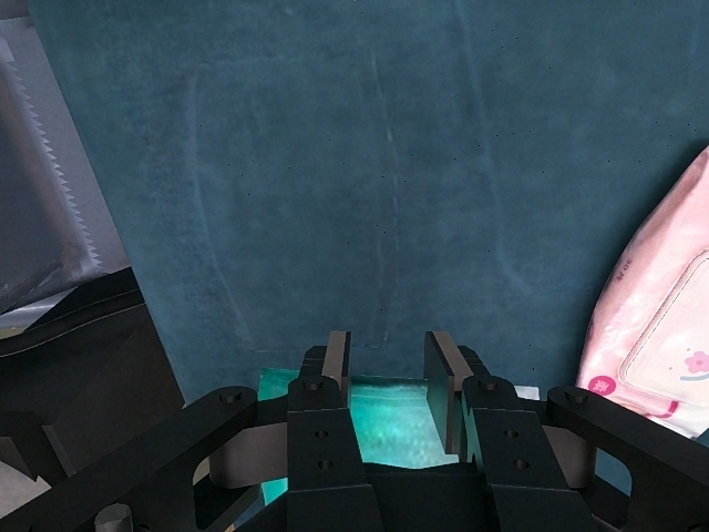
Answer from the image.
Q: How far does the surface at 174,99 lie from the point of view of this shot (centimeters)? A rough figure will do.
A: 28
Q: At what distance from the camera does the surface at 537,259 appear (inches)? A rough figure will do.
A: 12
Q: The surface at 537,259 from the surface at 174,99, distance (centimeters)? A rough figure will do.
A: 23
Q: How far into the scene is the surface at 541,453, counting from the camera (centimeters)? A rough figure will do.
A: 8
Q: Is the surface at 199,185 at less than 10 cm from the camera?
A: No.
